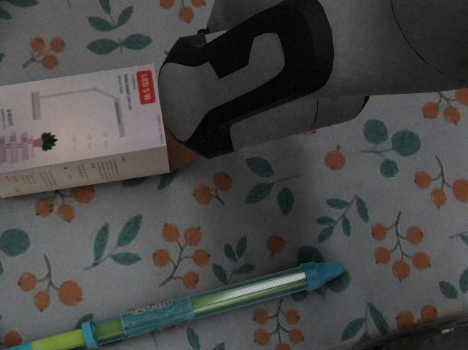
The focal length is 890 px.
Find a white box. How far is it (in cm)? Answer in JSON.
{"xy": [20, 148], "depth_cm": 96.8}
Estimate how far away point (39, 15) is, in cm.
109.5
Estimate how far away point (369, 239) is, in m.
1.044
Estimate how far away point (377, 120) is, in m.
1.077
